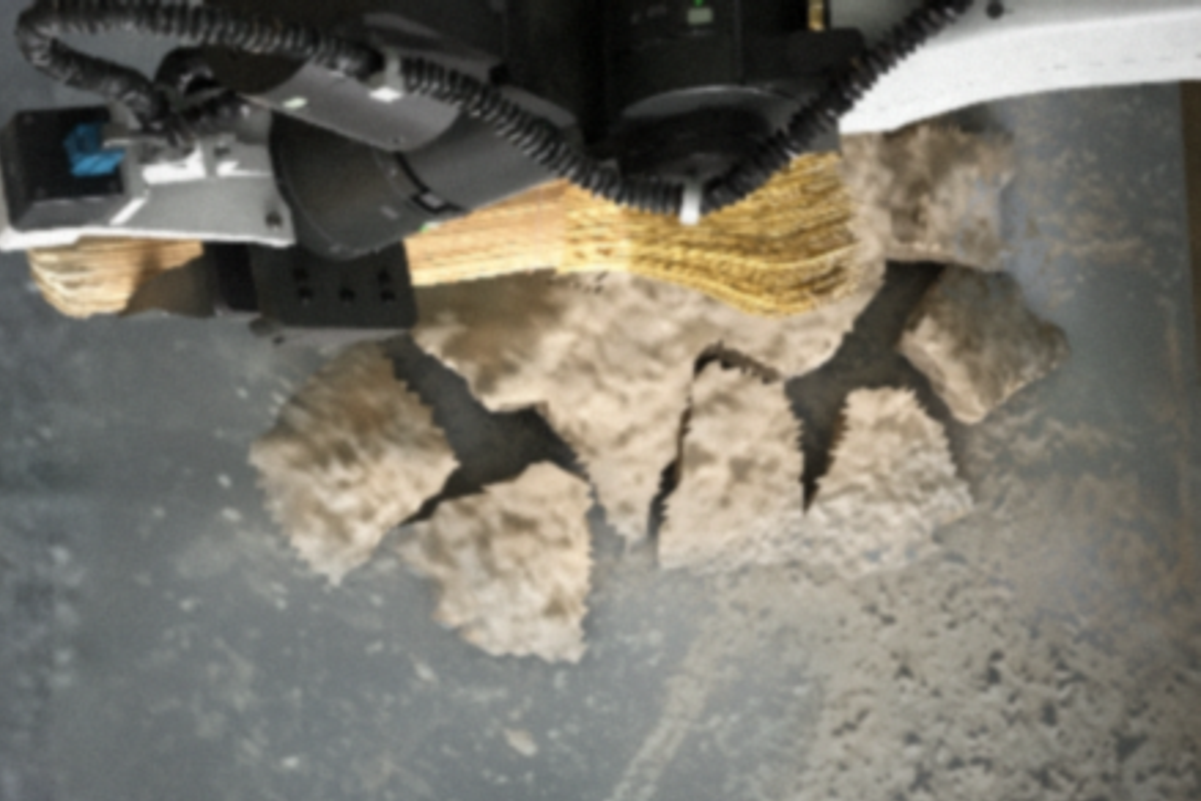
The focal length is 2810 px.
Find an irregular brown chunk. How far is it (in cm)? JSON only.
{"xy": [1004, 352], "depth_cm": 107.7}
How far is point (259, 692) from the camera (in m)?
1.033
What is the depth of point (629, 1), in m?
0.774
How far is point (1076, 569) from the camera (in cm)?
108.0
